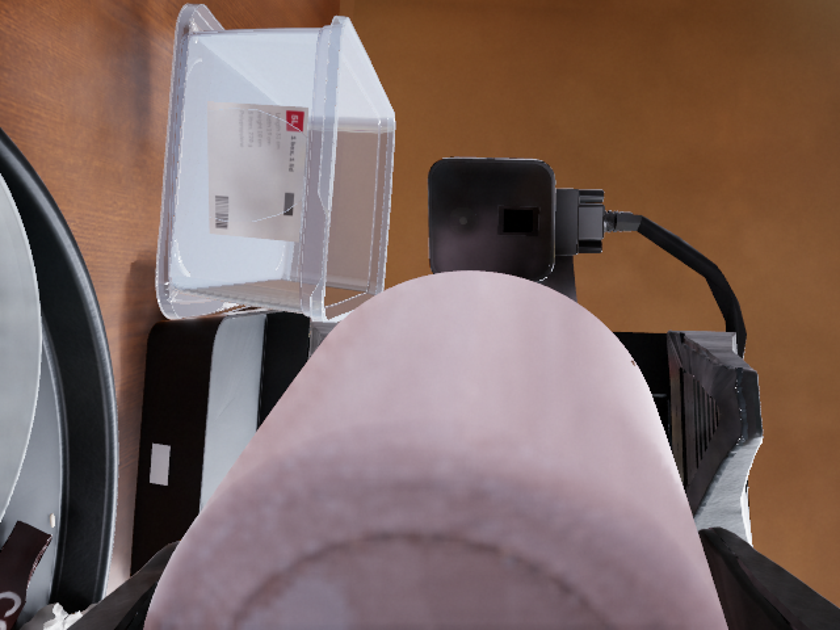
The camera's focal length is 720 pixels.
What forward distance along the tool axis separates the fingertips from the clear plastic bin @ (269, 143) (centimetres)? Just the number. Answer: 35.0
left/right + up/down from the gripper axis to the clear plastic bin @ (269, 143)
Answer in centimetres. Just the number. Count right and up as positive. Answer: -9.3, -2.4
